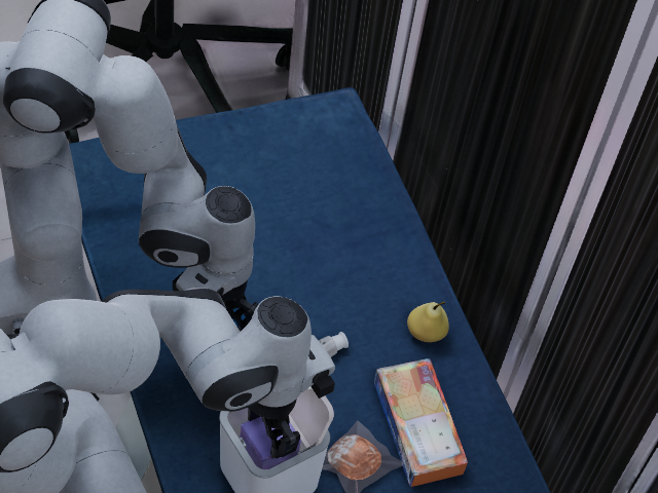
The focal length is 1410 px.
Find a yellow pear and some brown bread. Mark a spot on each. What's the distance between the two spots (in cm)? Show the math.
Yellow pear: pixel (424, 326), depth ≈ 242.4 cm
Brown bread: pixel (352, 469), depth ≈ 230.1 cm
Gap across the image ≈ 26.0 cm
Depth gap = 242.4 - 230.1 = 12.3 cm
Straight-line distance = √(gap across the image² + depth gap²) = √(26.0² + 12.3²) = 28.8 cm
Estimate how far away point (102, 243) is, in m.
2.54
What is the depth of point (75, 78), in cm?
184.9
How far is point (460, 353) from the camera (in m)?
2.47
